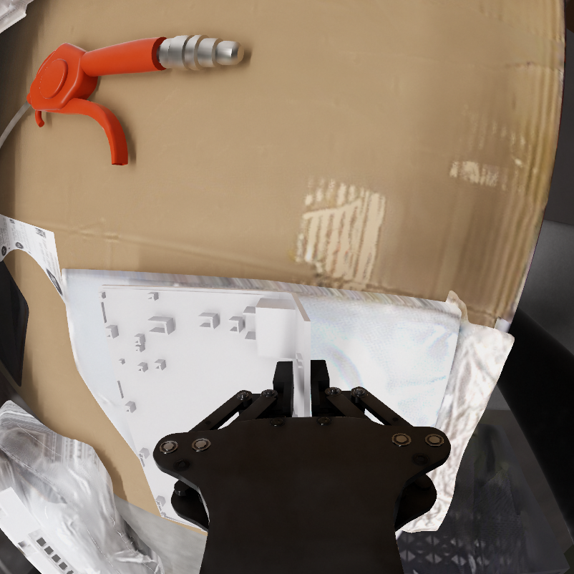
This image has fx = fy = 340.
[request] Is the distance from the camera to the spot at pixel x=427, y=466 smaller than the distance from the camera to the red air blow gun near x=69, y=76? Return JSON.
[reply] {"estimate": true}
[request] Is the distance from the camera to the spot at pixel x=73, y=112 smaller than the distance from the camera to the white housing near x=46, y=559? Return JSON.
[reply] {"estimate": true}
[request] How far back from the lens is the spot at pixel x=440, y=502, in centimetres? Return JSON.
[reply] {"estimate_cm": 22.2}
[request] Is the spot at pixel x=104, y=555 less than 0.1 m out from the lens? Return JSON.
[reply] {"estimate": false}
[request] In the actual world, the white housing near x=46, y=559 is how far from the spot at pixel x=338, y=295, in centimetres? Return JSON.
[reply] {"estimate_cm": 42.8}
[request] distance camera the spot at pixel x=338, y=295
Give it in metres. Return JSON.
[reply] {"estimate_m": 0.199}
